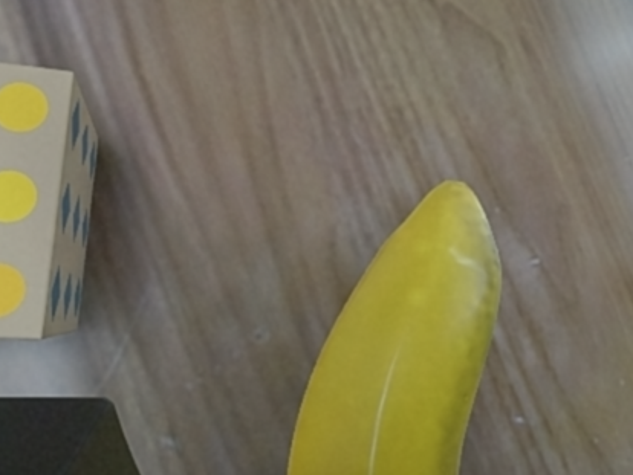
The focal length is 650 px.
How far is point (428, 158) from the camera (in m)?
0.222
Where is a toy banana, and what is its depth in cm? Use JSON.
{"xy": [364, 374], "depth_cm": 14.4}
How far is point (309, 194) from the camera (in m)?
0.207
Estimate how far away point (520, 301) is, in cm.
22.3
